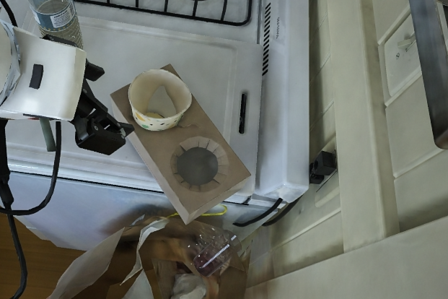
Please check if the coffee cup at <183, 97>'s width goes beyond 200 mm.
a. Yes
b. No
b
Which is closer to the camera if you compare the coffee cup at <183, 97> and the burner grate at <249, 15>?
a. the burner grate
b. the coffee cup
b
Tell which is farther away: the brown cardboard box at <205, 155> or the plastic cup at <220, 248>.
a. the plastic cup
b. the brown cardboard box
a
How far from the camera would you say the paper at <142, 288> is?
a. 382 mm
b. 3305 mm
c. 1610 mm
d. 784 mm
d
